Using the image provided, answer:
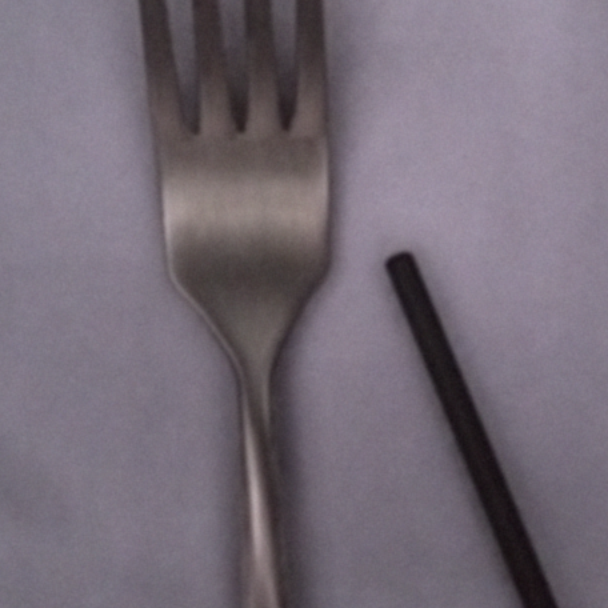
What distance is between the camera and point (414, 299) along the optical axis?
0.379 ft

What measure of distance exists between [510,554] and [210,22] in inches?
3.36

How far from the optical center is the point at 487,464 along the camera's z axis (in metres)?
0.121

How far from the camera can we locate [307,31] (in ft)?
0.326

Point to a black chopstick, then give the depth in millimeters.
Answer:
(491, 490), 121 millimeters

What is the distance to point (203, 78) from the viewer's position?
103mm

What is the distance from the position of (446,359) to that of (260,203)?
0.034 metres

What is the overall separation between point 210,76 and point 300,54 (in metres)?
0.012

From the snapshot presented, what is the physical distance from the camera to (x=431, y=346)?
0.117m

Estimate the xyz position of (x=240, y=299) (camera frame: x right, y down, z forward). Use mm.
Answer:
(-9, -1, 116)

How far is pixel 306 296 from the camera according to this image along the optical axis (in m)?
0.117

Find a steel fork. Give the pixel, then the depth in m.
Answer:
(223,258), 0.116 m

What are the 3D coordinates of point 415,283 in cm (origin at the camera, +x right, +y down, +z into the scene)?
(1.5, -0.3, 11.5)

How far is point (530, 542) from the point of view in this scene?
0.408 feet

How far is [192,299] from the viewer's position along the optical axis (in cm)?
11.6
